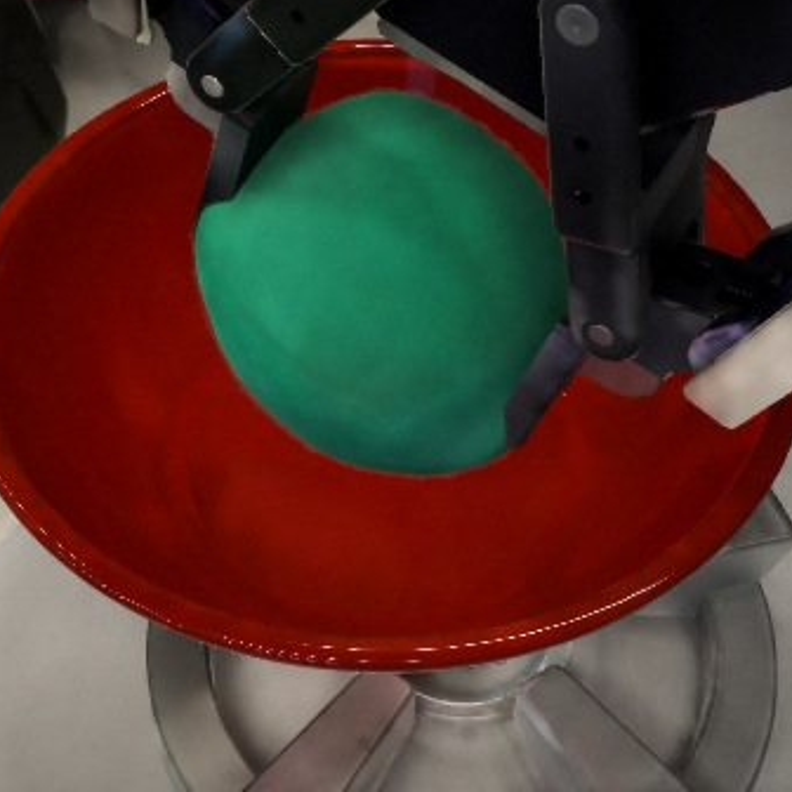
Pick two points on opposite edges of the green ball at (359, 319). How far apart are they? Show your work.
Actual span ~ 6.6 cm
Endpoints: (311, 452), (440, 100)
Span in the image = sqrt((440 - 311)**2 + (452 - 100)**2) = 375 px
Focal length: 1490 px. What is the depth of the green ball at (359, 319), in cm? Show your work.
Distance from the camera = focal length * actual span / span in the image = 1490 * 6.6 / 375 = 26.2 cm
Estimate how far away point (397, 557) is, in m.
0.302
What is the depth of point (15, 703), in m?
0.312
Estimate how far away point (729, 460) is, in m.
0.268
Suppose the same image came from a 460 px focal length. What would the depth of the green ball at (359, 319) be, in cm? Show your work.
Distance from the camera = focal length * actual span / span in the image = 460 * 6.6 / 375 = 8.1 cm
